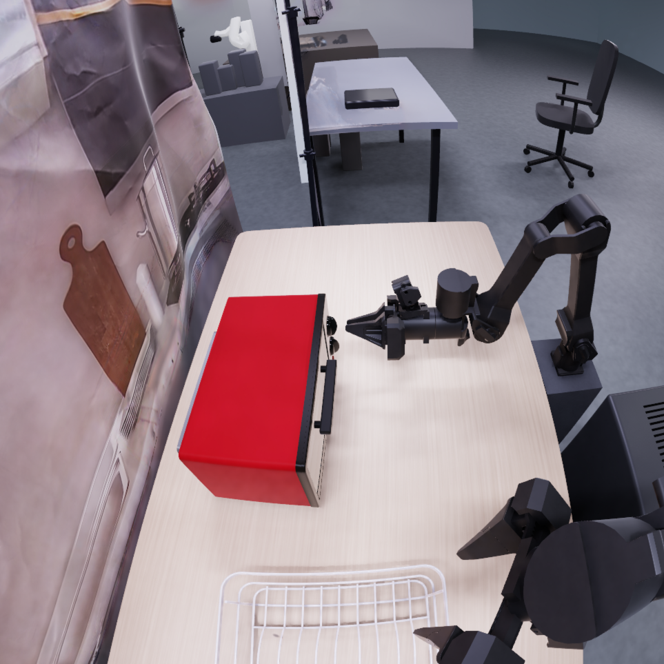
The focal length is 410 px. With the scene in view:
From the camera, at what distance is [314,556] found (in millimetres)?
590

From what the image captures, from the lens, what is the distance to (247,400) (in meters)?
0.574

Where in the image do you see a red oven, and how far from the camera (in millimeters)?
(261, 438), 531 millimeters

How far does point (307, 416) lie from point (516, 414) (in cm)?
42.9

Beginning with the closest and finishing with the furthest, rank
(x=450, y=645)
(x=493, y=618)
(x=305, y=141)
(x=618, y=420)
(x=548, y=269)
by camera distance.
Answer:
1. (x=450, y=645)
2. (x=493, y=618)
3. (x=618, y=420)
4. (x=305, y=141)
5. (x=548, y=269)

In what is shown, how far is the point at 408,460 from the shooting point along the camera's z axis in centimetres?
69.1

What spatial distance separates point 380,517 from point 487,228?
85.4 cm

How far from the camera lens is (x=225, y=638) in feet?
1.634

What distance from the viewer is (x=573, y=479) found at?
956 mm

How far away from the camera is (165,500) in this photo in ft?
2.165

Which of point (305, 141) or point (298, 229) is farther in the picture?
point (305, 141)

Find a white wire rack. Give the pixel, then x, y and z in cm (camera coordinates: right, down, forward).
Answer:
(284, 627), at (-5.6, 43.7, 48.8)

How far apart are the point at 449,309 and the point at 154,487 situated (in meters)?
0.616

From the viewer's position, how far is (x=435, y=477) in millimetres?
664

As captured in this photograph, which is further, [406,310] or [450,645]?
[406,310]

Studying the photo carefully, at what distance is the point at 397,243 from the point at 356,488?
2.222 feet

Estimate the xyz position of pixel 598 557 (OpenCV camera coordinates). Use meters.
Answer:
(0.116, 0.098, 0.131)

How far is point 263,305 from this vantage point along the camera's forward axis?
703 millimetres

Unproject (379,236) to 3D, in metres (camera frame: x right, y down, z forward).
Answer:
(0.136, -0.265, 1.118)
